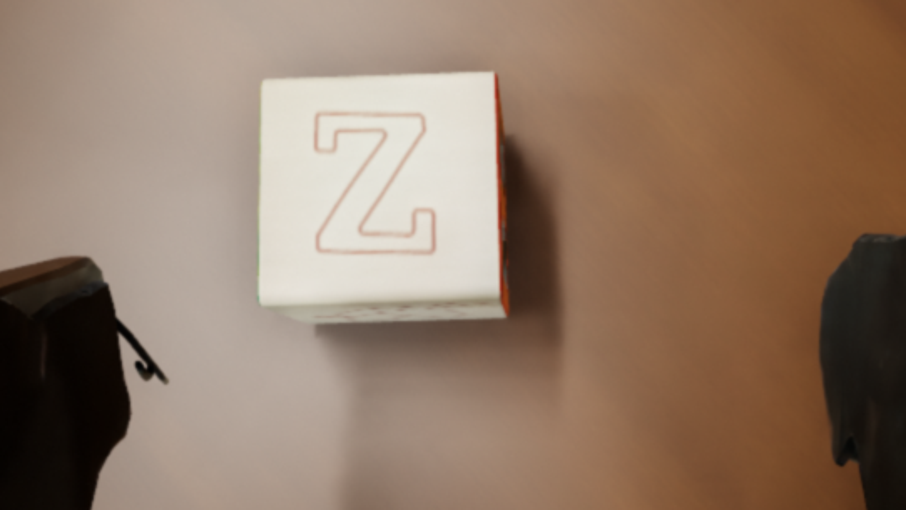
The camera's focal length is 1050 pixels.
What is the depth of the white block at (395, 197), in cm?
13.2
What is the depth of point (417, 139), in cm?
13.3
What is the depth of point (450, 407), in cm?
15.6
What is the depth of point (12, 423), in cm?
7.8
